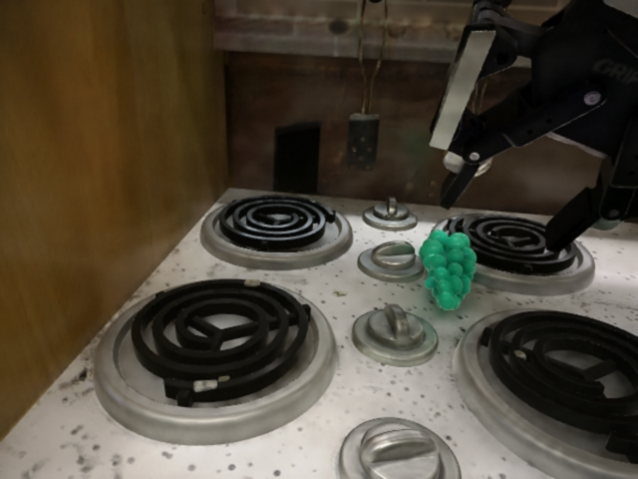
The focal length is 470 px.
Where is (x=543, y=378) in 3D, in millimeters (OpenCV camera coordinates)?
(115, 71, 241)

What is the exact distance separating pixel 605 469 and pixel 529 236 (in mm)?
244

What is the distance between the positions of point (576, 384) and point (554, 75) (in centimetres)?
15.2

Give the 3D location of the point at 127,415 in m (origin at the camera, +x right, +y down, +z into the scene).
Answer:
(-0.089, 0.082, 0.220)

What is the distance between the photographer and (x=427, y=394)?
0.25m

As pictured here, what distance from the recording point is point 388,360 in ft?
0.89

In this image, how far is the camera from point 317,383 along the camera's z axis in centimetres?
24.3

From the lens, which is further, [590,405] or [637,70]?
[590,405]

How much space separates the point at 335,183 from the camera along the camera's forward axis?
1.677 ft

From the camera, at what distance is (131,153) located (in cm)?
30.4

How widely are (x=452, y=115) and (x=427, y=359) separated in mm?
140

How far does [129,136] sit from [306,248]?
16.1cm

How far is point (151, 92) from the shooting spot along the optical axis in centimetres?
32.3

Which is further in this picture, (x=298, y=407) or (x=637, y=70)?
(x=298, y=407)

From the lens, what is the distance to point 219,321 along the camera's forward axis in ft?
0.95

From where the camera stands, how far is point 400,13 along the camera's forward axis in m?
0.41

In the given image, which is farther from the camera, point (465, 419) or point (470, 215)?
point (470, 215)
